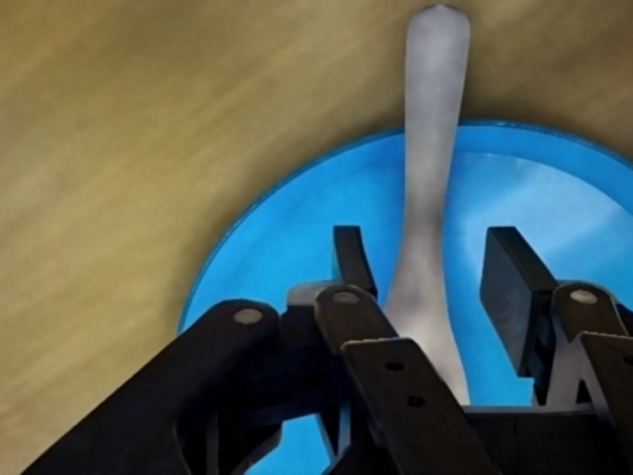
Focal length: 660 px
distance the silver spoon at (424, 131) to the point at (453, 115):
0.8 cm.
the silver spoon at (424, 131) distance from lens:
17.5 cm.
line length the point at (507, 416) to the point at (545, 185):
11.2 cm.
larger camera distance the point at (453, 115) or the point at (507, 416):
The point at (453, 115).
